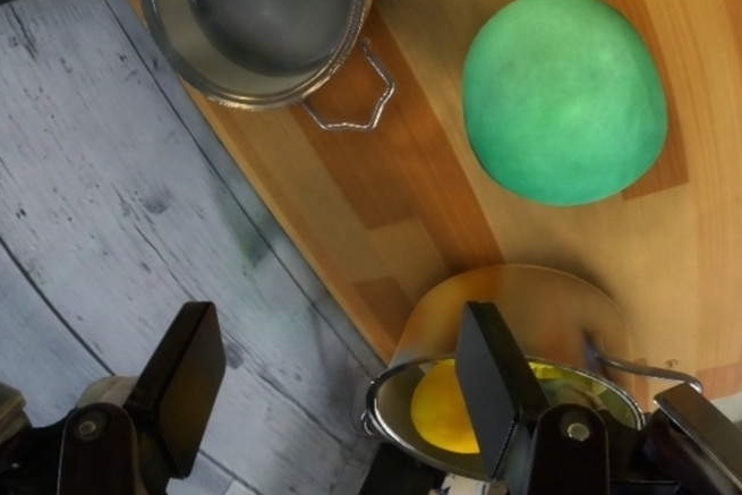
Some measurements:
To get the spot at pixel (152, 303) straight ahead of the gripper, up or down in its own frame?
down
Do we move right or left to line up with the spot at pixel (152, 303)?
left
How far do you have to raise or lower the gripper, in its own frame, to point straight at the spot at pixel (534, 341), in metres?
down: 0.03m
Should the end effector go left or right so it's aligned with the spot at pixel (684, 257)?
right
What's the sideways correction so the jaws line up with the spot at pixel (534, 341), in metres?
right: 0.07m
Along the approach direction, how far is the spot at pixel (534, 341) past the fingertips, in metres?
about 0.03m
